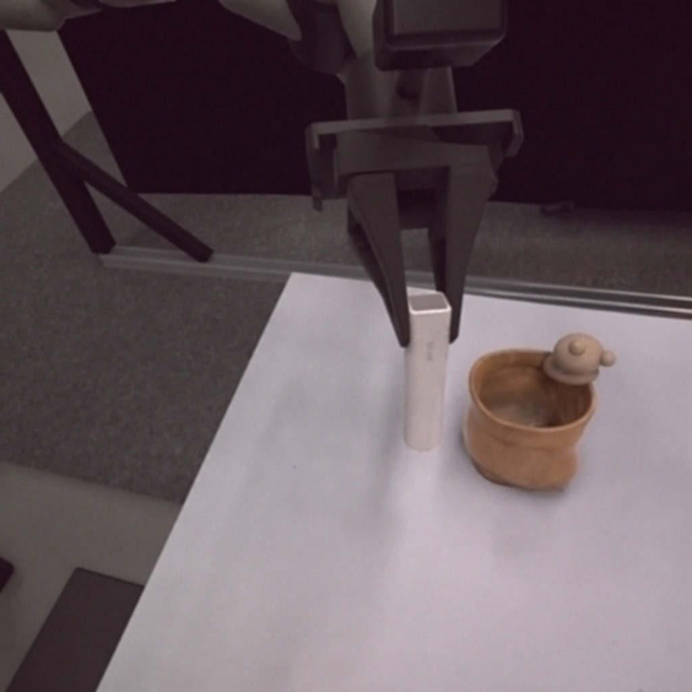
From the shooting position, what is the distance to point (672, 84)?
123.9cm

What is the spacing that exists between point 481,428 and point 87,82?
64.35 inches

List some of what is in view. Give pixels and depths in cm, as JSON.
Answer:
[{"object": "brown container", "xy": [542, 415], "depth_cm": 40.7}, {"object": "white tube", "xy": [425, 332], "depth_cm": 25.7}]

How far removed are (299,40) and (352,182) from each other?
4.60 inches

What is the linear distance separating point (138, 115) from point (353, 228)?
5.080 ft

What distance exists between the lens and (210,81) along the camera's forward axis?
1.487 metres

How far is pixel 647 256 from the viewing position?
4.591 feet

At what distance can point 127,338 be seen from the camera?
1.380m

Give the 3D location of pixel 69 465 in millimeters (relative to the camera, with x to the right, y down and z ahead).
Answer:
(-583, 253, 1151)

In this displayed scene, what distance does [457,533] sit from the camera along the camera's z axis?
0.364 meters

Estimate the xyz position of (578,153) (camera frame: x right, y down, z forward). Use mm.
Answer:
(598, -496, 1406)

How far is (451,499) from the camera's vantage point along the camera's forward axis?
14.97 inches

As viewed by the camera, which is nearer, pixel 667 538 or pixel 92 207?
pixel 667 538

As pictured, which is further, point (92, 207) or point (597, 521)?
point (92, 207)

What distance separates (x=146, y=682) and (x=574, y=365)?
1.047ft

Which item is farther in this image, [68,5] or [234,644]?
[68,5]

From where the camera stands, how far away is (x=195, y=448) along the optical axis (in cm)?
115.0

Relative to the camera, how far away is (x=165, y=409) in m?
1.224
